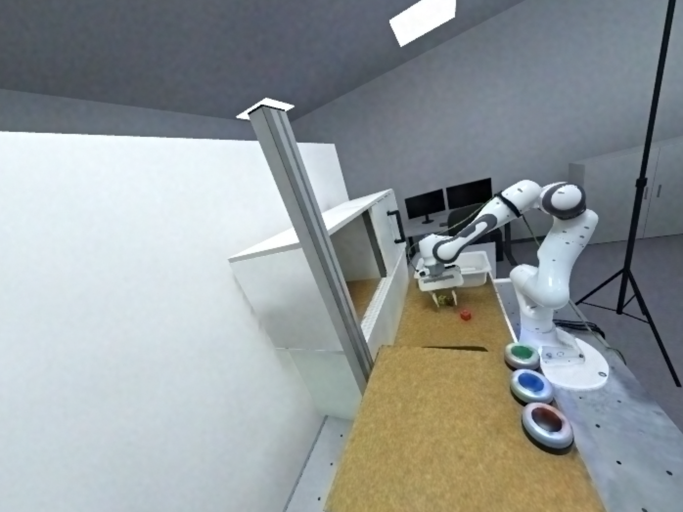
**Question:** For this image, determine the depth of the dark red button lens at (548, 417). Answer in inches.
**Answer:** 13.6in

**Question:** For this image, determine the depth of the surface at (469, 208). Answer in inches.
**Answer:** 92.2in

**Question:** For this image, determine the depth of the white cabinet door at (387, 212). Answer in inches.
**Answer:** 47.6in

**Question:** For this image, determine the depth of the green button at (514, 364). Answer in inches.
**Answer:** 18.4in

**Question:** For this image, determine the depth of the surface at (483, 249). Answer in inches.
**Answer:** 76.3in

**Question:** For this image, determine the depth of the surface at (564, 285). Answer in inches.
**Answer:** 27.1in

